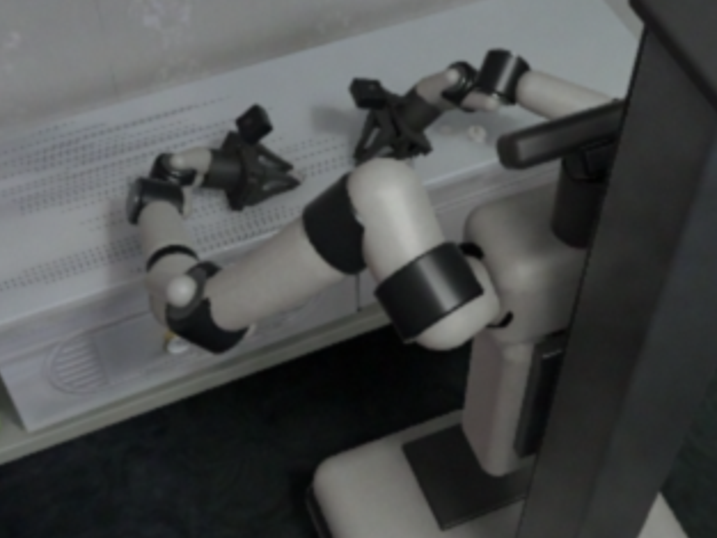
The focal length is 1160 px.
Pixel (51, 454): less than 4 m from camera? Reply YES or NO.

YES

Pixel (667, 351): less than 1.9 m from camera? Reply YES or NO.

YES

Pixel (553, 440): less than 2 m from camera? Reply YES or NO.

YES

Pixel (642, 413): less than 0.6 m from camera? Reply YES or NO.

NO

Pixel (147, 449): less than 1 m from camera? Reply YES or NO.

NO

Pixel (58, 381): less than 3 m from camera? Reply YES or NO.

YES

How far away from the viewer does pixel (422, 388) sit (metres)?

2.02 m

